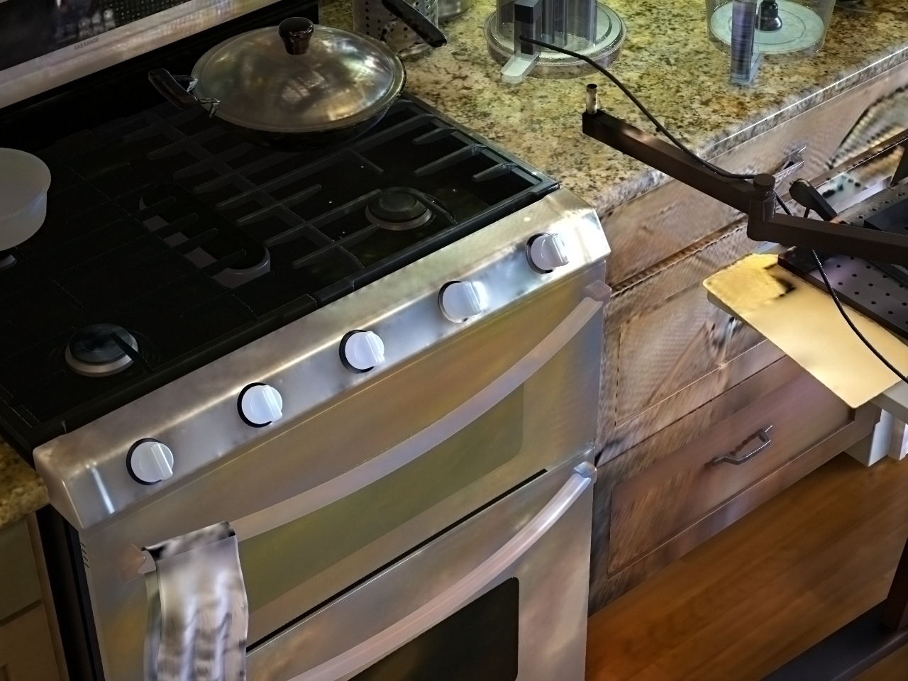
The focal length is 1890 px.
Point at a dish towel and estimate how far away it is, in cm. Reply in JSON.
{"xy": [187, 577], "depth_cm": 202.4}
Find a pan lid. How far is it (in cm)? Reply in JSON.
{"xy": [316, 90], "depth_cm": 234.9}
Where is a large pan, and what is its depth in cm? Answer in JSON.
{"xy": [177, 93], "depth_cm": 231.2}
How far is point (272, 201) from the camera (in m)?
2.321
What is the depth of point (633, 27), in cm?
272.1
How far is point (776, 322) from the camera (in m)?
2.220
